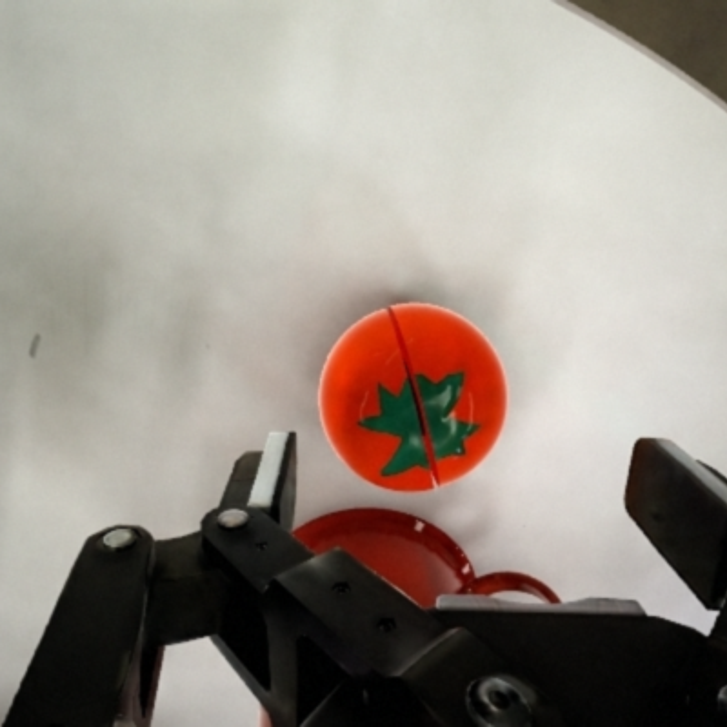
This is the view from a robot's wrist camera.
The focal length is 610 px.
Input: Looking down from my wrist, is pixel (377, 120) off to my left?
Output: yes
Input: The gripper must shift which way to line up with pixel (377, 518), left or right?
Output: left
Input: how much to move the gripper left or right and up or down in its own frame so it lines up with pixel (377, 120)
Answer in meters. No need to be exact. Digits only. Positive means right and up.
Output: -0.02, 0.08
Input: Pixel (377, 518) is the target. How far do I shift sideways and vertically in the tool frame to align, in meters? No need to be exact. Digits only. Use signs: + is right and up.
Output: -0.02, -0.06
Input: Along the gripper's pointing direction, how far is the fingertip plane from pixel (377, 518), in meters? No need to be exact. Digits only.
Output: 0.05
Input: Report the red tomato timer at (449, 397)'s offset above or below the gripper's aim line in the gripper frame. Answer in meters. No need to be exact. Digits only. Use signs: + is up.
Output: 0.01
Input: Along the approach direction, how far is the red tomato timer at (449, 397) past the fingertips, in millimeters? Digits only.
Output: 8
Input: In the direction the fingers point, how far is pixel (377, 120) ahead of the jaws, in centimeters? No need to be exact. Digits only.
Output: 5
